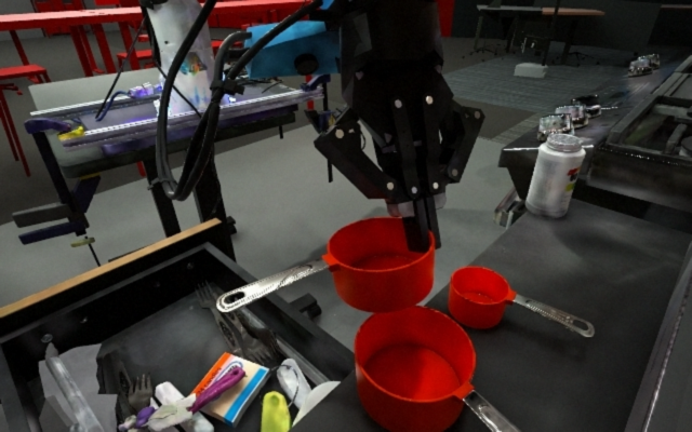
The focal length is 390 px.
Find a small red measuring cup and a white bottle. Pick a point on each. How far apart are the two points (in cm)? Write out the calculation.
Small red measuring cup: pixel (478, 293), depth ≈ 39.7 cm
White bottle: pixel (564, 172), depth ≈ 48.4 cm
Offset across the image ≈ 19.1 cm
Depth offset = 48.4 - 39.7 = 8.7 cm
Total distance = √(offset across the image² + depth offset²) = √(19.1² + 8.7²) = 21.0 cm
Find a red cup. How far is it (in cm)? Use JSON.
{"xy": [364, 267], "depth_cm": 29.8}
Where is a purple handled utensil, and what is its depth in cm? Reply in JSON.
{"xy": [173, 414], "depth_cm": 38.6}
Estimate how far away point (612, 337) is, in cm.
35.0
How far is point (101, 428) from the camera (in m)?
0.381
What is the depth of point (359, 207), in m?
2.241
